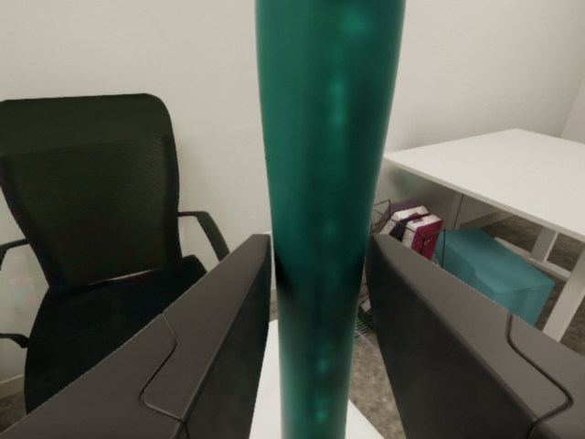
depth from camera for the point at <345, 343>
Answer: approx. 3.3 inches
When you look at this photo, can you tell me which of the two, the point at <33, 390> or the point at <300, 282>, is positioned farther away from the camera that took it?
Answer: the point at <33, 390>
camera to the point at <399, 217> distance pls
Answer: approx. 57.4 inches
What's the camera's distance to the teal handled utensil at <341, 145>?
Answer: approx. 2.3 inches
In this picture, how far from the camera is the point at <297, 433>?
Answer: approx. 3.8 inches
